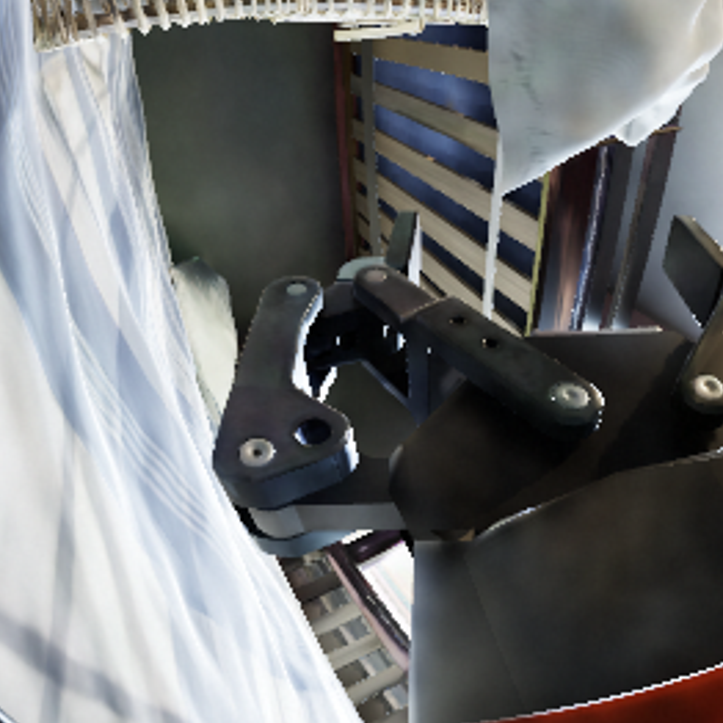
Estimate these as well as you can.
How much more depth does the surface at 235,219 have than the surface at 558,299 (centimeters)? Round it. Use a full sentence.
Along the optical axis, the surface at 235,219 is offset behind the surface at 558,299 by 77 cm.
distance camera the surface at 269,48
(Unit: centimeters) Round it. Use a full sentence.
The distance from the camera to the surface at 269,48 is 140 cm.
Compute the depth of the surface at 578,241 in camera coordinates. (Unit: centimeters) Round it. Use a full sentence.
The distance between the lens and the surface at 578,241 is 89 cm.
